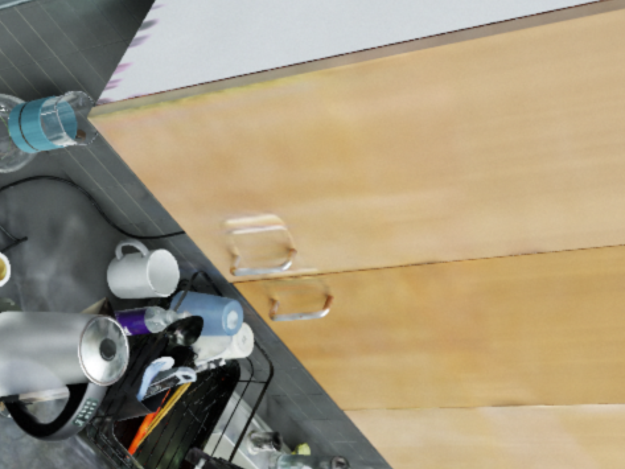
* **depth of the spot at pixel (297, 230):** 1.6 m
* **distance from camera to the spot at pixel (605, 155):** 1.3 m
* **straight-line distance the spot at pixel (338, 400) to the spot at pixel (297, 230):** 0.4 m
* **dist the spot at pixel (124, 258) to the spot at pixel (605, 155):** 1.2 m
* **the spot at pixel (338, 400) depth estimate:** 2.0 m
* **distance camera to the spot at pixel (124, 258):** 2.3 m
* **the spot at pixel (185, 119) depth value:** 1.5 m
